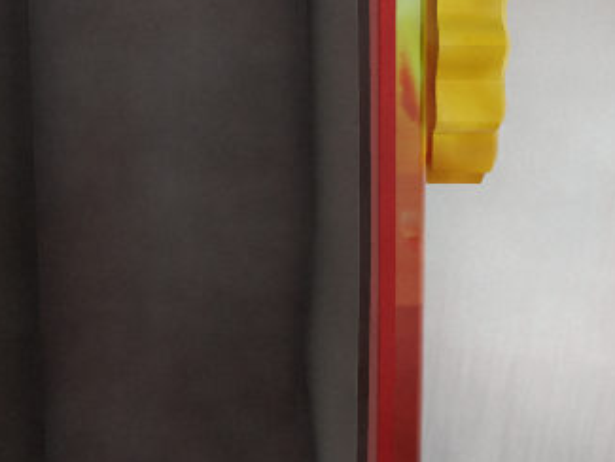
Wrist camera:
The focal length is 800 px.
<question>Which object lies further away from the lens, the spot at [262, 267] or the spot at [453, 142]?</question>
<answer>The spot at [262, 267].</answer>
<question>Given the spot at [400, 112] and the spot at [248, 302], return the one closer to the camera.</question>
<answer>The spot at [400, 112].</answer>
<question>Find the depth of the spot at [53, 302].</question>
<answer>21.7 cm.</answer>
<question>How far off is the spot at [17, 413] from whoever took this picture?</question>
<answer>21.2 cm.</answer>
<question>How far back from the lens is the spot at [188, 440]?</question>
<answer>22.2 cm.</answer>
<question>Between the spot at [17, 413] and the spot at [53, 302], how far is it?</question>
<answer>3.0 cm.</answer>
